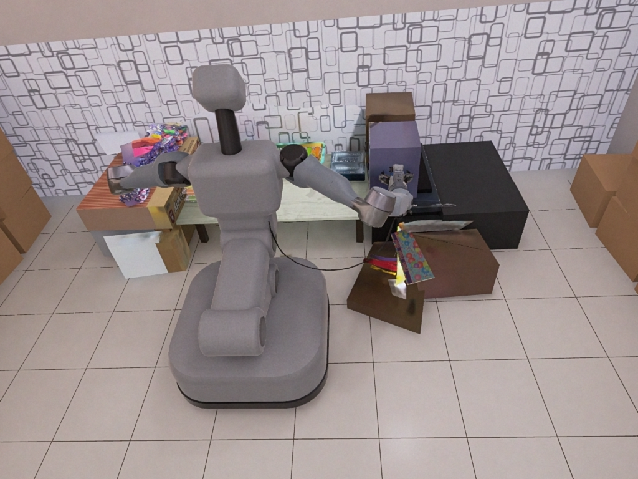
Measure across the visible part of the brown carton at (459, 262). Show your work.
Physical size ≈ 28.6 cm
Endpoints: (428, 265), (496, 260)
Size in pixels = √((496 - 428)² + (265 - 260)²) = 68 px
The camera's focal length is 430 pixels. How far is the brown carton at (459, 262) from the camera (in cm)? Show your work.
Distance from the camera = focal length · physical size / size in pixels = 430 · 28.6 / 68 = 180.9 cm
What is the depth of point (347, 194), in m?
1.38
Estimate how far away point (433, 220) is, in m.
2.03
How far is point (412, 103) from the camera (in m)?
2.18
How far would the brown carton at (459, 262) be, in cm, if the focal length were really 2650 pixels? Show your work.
Distance from the camera = focal length · physical size / size in pixels = 2650 · 28.6 / 68 = 1114.6 cm
